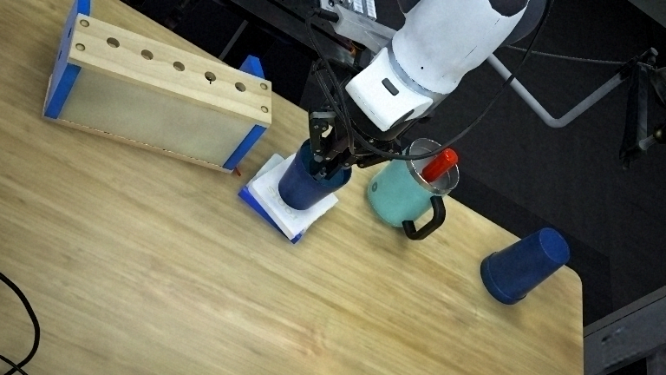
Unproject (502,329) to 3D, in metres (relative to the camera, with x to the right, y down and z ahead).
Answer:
(0.252, 0.211, 1.178)

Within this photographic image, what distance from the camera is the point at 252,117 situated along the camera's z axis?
37.87 inches

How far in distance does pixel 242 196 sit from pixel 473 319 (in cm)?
39.0

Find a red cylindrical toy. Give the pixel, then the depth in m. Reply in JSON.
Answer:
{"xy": [440, 161], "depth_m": 1.093}

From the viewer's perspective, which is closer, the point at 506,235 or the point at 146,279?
the point at 146,279

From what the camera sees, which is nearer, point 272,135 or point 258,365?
point 258,365

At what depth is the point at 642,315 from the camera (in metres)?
1.843

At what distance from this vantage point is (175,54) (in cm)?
94.9

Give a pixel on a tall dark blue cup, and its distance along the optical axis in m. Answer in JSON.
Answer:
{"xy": [523, 271], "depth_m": 1.159}

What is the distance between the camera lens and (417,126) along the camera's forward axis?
2657 mm

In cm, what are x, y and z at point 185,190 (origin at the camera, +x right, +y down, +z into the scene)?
(-18.7, 0.4, 100.3)

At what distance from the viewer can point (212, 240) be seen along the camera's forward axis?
98.6 cm

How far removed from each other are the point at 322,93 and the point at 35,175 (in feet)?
5.375

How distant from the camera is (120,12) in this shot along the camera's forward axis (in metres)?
1.102

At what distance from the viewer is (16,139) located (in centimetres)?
91.4

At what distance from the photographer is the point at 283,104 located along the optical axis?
46.43 inches

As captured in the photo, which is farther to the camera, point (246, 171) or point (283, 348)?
point (246, 171)

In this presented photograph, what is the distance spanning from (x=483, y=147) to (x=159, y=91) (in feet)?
6.620

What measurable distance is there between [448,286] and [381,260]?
0.392 ft
